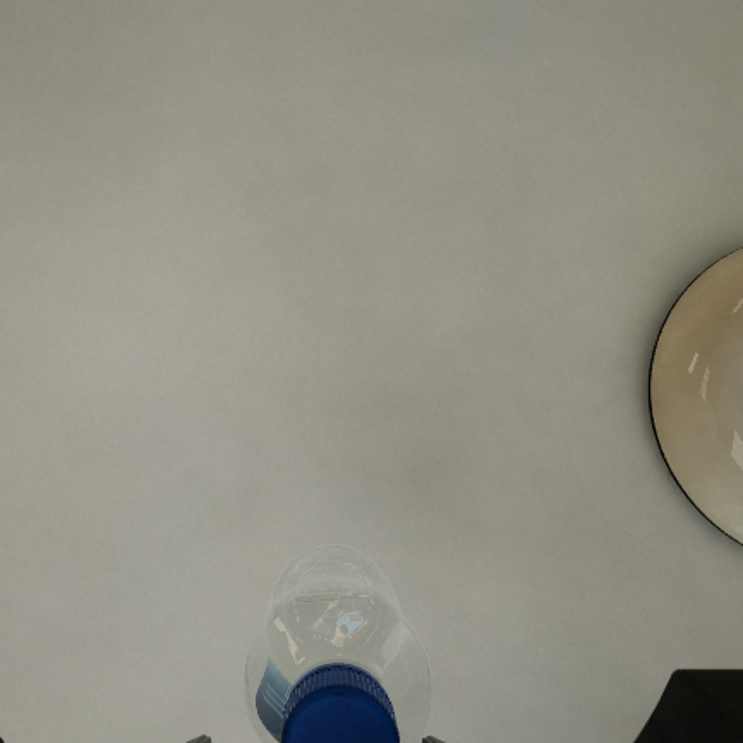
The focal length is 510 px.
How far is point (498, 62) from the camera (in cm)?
30.1
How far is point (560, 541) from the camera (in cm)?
27.7
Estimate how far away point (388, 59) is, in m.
0.30
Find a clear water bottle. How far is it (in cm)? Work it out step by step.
Position in the image: (299, 632)
Edge pixels: (247, 653), (427, 656)
Span in pixels = √((427 - 247)² + (656 - 653)²) = 180 px
Real span ≈ 5.9 cm
Distance from the camera = focal length · real span / span in pixels = 510 · 5.9 / 180 = 16.7 cm
